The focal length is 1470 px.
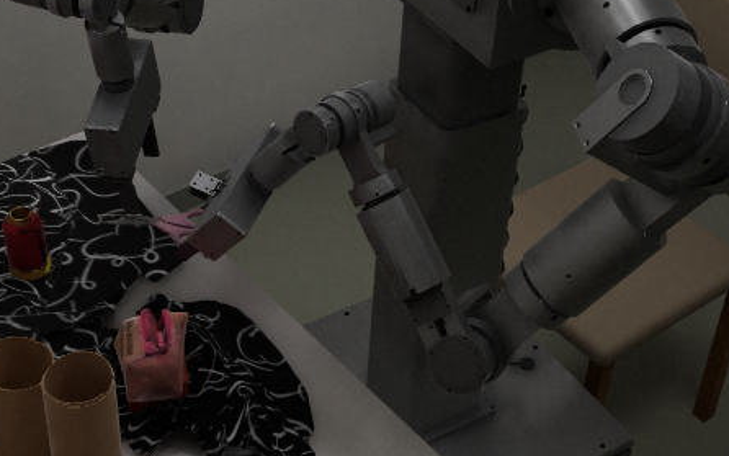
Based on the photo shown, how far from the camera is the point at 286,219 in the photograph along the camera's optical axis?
11.432 feet

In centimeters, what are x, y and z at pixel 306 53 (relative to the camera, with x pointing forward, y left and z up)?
(347.8, 13.7, 41.4)

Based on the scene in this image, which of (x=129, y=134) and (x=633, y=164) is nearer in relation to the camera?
(x=633, y=164)

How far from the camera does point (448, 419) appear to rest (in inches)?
96.40

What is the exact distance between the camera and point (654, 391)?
3.115m

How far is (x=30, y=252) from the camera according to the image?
81.79 inches

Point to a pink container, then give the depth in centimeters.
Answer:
[138,345], 183.9 centimeters

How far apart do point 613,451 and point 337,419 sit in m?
0.694

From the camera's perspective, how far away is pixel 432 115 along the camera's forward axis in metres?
2.043

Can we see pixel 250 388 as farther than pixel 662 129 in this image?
Yes

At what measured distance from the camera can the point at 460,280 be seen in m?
2.234

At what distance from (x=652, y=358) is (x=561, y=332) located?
641 millimetres

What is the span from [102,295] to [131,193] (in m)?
0.272

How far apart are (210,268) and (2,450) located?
2.218 ft

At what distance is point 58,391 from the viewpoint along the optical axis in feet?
4.793

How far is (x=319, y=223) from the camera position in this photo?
11.422 ft

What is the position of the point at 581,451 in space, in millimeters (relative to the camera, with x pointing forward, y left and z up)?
(2435, -361, -373)

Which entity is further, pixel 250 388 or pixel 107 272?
pixel 107 272

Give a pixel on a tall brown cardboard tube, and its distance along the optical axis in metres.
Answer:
(71, 419), 1.405 metres
